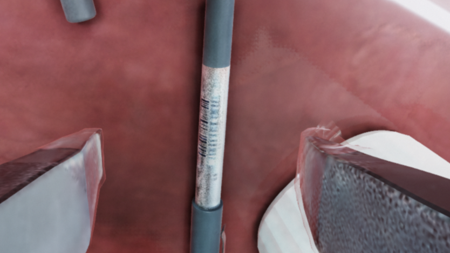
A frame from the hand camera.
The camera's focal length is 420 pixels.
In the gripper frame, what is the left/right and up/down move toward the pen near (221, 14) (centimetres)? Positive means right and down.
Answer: [0.7, -2.6]
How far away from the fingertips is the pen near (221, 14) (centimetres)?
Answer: 5.3
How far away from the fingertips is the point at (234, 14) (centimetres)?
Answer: 6.4
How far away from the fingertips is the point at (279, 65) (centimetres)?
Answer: 7.0
